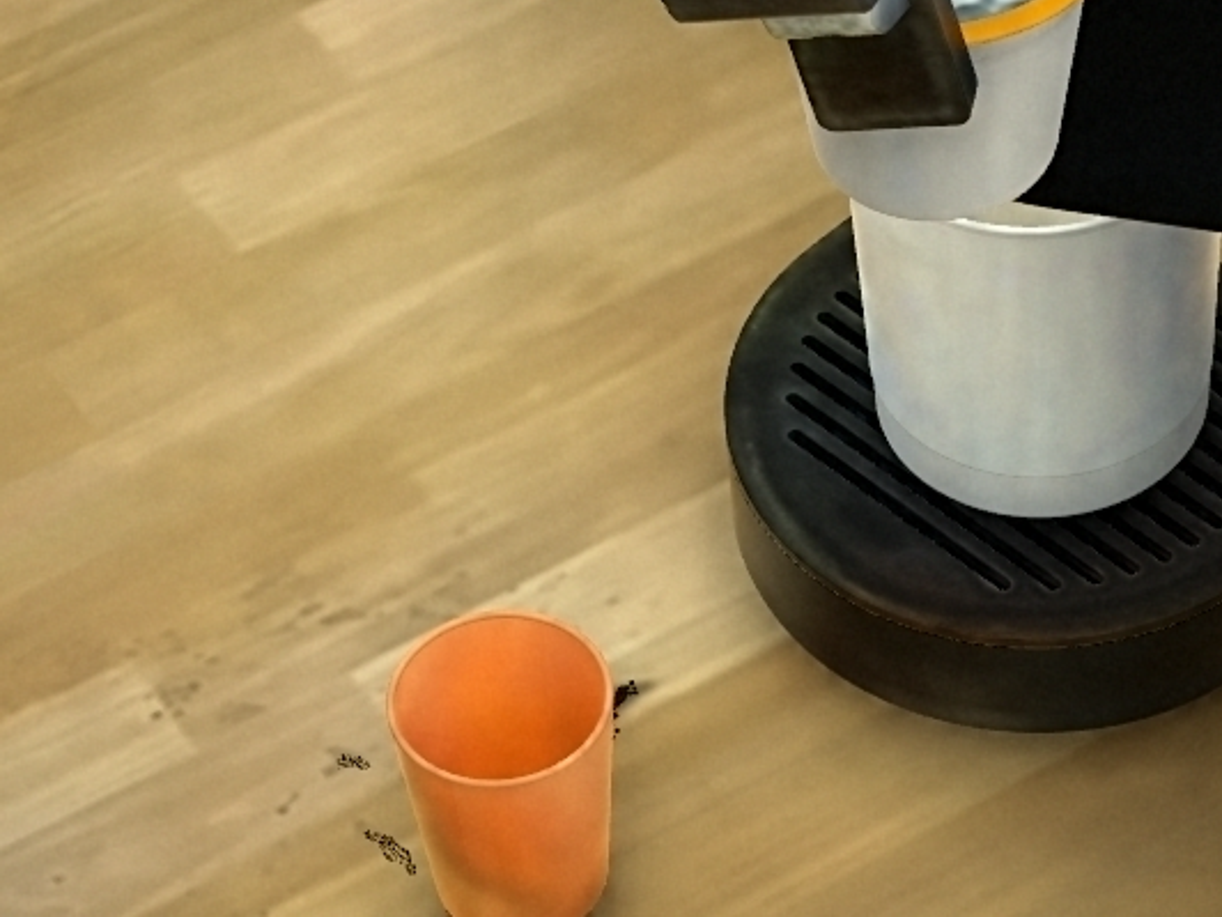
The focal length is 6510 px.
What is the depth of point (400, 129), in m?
1.342
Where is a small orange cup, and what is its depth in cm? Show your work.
Pixel: (506, 761)
Endpoints: (399, 763), (610, 763)
Span in pixels = 610 − 399 = 211 px
Real span ≈ 3.8 cm
Distance from the camera = focal length × real span ÷ span in pixels = 6510 × 3.8 ÷ 211 = 117.2 cm
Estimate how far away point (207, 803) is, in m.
1.226
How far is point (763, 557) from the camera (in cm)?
123.8
